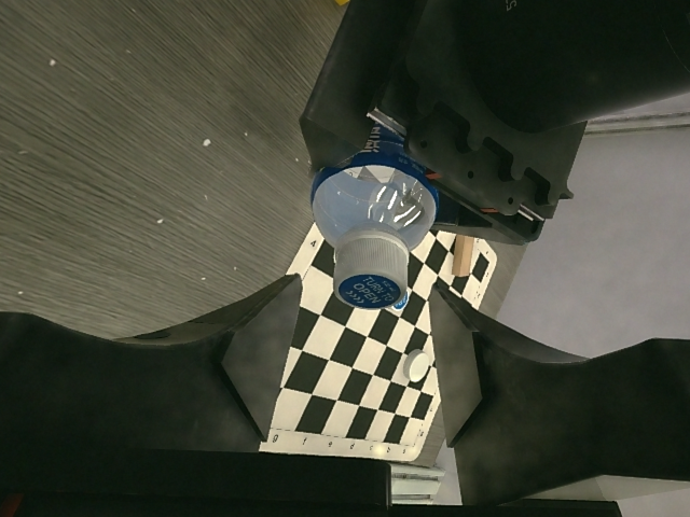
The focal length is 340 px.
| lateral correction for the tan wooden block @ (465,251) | 11.8 cm right |
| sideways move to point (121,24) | 14.5 cm left |
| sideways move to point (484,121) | 3.8 cm right |
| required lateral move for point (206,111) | Left |
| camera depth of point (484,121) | 10.3 cm |
